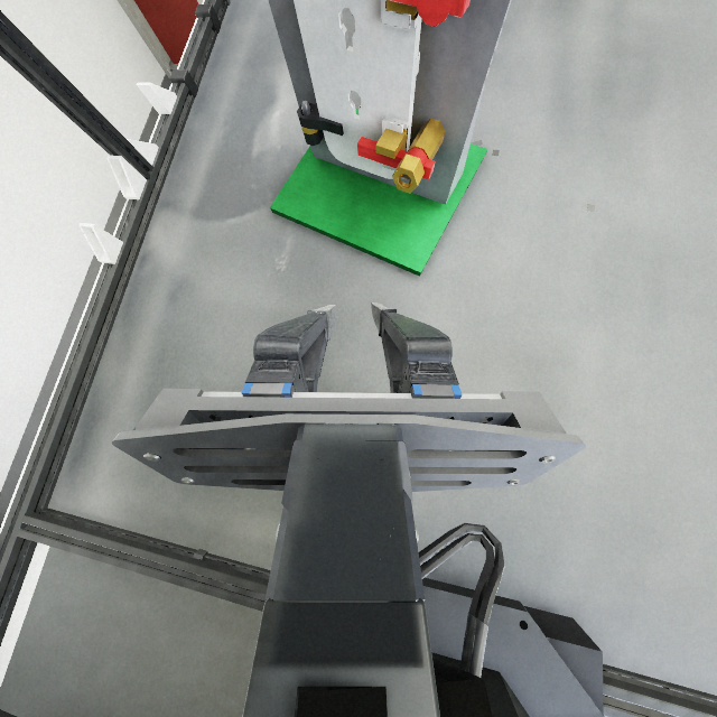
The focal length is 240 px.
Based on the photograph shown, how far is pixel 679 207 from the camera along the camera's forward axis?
9.56 inches

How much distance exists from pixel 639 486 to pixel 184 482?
33.7 centimetres

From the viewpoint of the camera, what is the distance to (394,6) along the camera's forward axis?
0.13 meters

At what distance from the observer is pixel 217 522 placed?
0.23 meters

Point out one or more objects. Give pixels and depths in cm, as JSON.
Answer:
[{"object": "nut", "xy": [407, 166], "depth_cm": 18.8}, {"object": "golden-yellow angled block", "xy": [392, 138], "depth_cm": 19.2}, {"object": "lever", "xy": [366, 149], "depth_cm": 20.3}]

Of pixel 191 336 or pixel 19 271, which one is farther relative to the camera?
pixel 19 271

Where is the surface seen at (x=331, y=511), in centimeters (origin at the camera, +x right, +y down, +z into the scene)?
(-0.6, 3.2, 5.0)

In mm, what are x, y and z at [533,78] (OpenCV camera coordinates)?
(216, -344, 290)

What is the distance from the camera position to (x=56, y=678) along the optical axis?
22.4 centimetres

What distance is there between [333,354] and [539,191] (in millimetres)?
293

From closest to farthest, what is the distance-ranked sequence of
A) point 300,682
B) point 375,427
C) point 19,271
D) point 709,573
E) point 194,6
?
point 300,682 < point 375,427 < point 709,573 < point 19,271 < point 194,6

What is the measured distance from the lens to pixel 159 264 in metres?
0.30

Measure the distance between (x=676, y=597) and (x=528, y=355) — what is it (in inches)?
8.51

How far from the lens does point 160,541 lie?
23.4 centimetres

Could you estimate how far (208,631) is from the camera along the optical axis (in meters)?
0.22

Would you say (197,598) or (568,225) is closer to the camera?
(197,598)

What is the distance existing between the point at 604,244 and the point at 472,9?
233mm

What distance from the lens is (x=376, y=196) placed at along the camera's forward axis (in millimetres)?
273
